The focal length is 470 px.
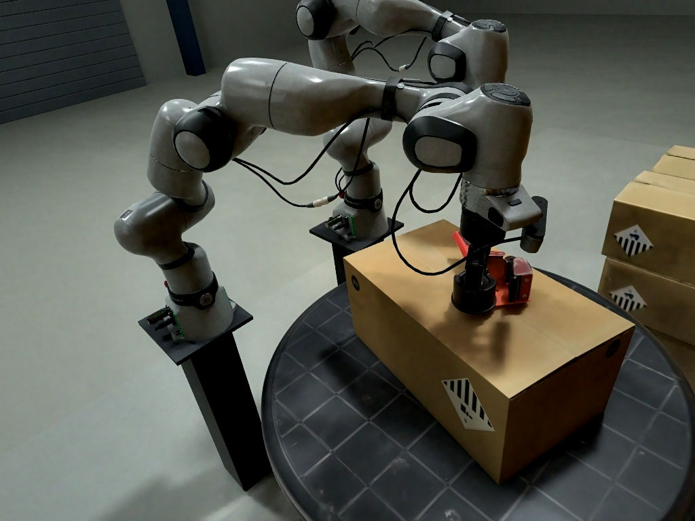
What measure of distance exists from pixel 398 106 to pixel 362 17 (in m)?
0.462

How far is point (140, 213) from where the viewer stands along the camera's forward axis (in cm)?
100.3

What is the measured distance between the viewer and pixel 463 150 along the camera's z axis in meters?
0.667

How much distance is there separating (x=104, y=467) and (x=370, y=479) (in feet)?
4.428

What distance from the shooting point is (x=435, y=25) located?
44.37 inches

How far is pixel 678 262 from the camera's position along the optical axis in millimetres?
1577

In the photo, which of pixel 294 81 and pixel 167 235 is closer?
pixel 294 81

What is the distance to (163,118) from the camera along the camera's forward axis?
2.834 feet

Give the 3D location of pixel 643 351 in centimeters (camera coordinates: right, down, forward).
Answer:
(66.1, 20.3, 106.1)

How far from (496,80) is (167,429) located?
1708 millimetres

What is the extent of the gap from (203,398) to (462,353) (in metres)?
0.884

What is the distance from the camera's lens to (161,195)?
1.053 meters

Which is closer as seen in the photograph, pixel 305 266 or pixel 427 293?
pixel 427 293

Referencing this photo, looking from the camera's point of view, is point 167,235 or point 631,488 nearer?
point 631,488

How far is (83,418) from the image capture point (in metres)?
1.967

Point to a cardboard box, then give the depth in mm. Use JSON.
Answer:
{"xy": [682, 163], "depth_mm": 1781}

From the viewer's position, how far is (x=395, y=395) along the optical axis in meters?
1.029

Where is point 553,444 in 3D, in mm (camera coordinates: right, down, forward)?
(383, 341, 882)
